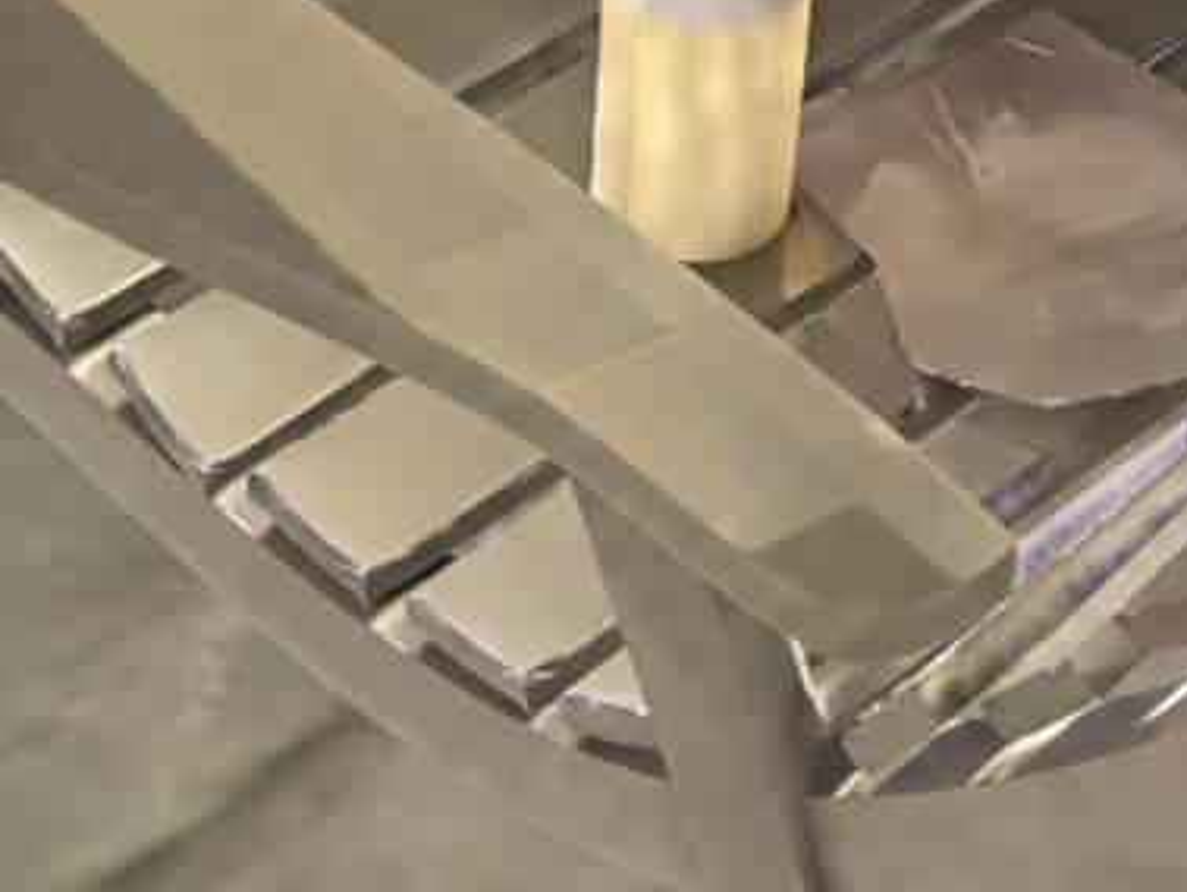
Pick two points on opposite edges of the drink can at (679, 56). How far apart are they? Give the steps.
True size ≈ 5.6 cm
Opposite edges: (600, 52), (803, 63)
Size in pixels = √((803 − 600)² + (63 − 52)²) = 203 px
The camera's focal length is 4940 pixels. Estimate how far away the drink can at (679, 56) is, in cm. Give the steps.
Depth = focal length × true size ÷ size in pixels = 4940 × 5.6 ÷ 203 = 136.3 cm
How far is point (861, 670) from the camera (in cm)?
118.3
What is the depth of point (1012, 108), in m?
1.448
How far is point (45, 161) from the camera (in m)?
1.152
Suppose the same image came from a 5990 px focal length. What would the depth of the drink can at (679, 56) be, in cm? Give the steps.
Depth = focal length × true size ÷ size in pixels = 5990 × 5.6 ÷ 203 = 165.2 cm
